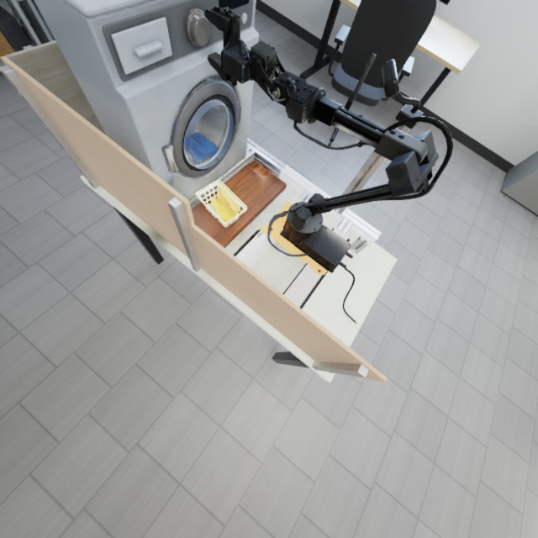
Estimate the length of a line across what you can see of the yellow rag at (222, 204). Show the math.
True size: about 7.7 cm
Opposite edges: (216, 212), (231, 196)
Apparent size = sqrt((231 - 216)^2 + (212 - 196)^2) = 22 px
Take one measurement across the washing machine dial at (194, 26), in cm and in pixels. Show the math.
True size: about 4.5 cm
Opposite edges: (185, 26), (209, 26)
Apparent size = 209 - 185 = 24 px
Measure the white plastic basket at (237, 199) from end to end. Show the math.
True size: about 15.3 cm
Opposite edges: (205, 186), (237, 218)
Apparent size = sqrt((237 - 205)^2 + (218 - 186)^2) = 45 px
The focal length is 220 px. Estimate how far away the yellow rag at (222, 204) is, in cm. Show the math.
Depth = focal length * true size / apparent size = 220 * 7.7 / 22 = 77.0 cm
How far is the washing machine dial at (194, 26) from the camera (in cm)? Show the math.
Depth = focal length * true size / apparent size = 220 * 4.5 / 24 = 41.2 cm
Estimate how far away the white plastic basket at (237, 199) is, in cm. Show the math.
Depth = focal length * true size / apparent size = 220 * 15.3 / 45 = 74.8 cm
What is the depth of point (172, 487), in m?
1.133
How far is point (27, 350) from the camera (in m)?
1.231
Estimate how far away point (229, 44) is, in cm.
37.3
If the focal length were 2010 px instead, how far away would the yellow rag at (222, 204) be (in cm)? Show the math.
Depth = focal length * true size / apparent size = 2010 * 7.7 / 22 = 703.5 cm
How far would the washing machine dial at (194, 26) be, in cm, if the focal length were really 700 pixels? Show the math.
Depth = focal length * true size / apparent size = 700 * 4.5 / 24 = 131.2 cm
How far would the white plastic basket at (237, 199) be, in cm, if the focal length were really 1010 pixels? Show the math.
Depth = focal length * true size / apparent size = 1010 * 15.3 / 45 = 343.4 cm
